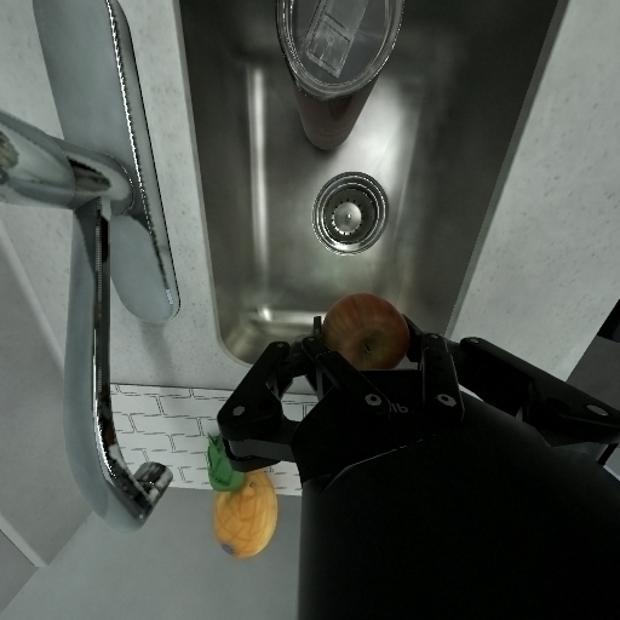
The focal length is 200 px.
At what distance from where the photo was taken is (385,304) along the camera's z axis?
131 mm

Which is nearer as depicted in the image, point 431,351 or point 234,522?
point 431,351

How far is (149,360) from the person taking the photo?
25.1 centimetres

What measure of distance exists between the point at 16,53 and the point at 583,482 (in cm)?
36.5

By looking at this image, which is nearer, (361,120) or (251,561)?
(361,120)

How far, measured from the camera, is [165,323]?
0.760 ft

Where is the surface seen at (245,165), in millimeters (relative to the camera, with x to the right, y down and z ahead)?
(-92, -205, 284)

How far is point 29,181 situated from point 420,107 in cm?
38.9

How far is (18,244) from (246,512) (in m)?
0.392

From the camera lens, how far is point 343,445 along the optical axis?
0.063 meters

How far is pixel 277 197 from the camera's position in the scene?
0.312 meters

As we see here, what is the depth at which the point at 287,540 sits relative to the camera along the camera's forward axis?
1.707ft

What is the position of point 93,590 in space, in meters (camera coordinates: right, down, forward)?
(-0.300, 0.390, 0.279)

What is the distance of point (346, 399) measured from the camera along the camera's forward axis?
3.08 inches

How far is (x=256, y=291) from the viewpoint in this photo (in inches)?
14.09

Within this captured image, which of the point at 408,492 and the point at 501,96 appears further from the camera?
the point at 501,96

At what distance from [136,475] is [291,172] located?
36.1 centimetres
